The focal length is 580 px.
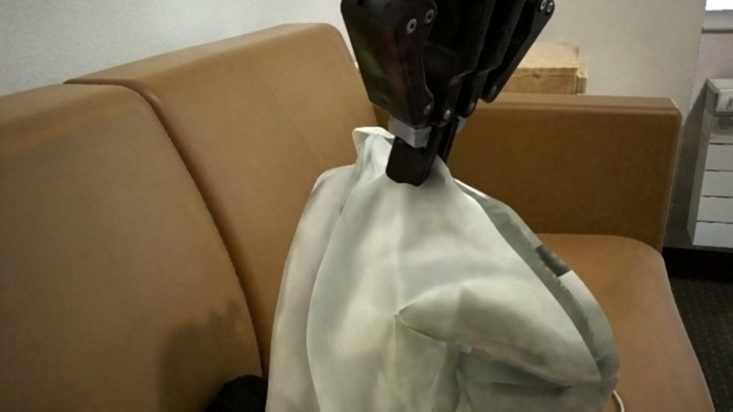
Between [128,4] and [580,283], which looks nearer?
[580,283]

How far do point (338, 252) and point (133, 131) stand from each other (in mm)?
386

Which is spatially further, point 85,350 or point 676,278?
point 676,278

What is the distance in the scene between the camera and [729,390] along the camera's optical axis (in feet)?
4.46

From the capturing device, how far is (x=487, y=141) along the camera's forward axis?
113.3cm

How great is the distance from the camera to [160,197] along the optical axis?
0.58m

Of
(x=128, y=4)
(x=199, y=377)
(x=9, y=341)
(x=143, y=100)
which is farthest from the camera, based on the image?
(x=128, y=4)

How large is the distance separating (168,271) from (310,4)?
92.7 centimetres

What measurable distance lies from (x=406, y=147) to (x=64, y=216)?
0.34 m

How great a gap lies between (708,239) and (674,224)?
0.16 meters

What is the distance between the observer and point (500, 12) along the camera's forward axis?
0.805 ft

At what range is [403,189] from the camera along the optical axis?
28.5cm

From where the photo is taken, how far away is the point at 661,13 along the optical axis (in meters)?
1.57

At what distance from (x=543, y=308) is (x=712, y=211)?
62.54 inches

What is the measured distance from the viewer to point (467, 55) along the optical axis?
236mm

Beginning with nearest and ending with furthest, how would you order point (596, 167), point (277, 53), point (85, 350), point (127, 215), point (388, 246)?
point (388, 246), point (85, 350), point (127, 215), point (277, 53), point (596, 167)

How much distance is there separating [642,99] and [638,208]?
0.664 feet

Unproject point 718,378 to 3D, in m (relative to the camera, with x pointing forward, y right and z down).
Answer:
(1.400, 0.847, 0.415)

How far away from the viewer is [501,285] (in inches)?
9.52

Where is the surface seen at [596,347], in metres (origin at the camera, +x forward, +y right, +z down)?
(0.284, 0.113, 0.069)

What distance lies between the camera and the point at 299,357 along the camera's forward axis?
0.977 ft

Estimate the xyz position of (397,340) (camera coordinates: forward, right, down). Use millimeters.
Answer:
(209, 11, 49)

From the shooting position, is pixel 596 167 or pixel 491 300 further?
pixel 596 167
